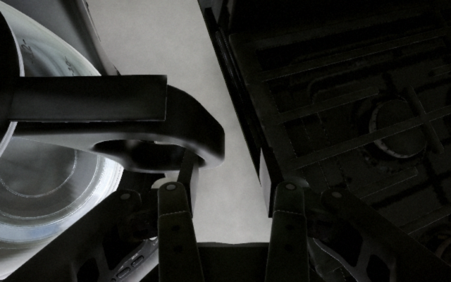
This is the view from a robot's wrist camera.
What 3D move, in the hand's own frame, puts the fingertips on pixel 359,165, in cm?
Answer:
right by 17.6; down by 9.7; forward by 16.0
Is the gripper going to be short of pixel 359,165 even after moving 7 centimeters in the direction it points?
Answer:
Yes.
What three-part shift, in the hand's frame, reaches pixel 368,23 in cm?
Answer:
right by 18.2; up by 7.4; forward by 22.9
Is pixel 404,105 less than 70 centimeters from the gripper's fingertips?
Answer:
Yes.
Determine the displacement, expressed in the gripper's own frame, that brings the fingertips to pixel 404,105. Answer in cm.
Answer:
right by 23.8; down by 2.5; forward by 19.6
